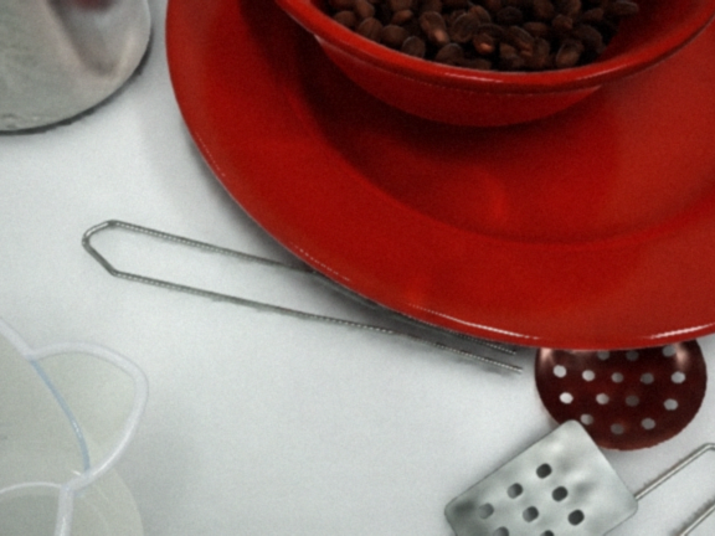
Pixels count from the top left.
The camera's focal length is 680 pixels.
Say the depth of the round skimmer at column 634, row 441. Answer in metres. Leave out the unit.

0.182

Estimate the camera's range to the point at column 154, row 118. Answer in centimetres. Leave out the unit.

24.3

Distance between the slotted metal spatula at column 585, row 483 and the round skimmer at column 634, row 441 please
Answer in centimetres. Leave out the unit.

1.9

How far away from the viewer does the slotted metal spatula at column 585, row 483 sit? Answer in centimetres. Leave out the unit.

17.7

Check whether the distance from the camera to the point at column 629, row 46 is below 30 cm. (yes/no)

Yes

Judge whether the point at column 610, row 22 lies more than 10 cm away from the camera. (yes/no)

Yes

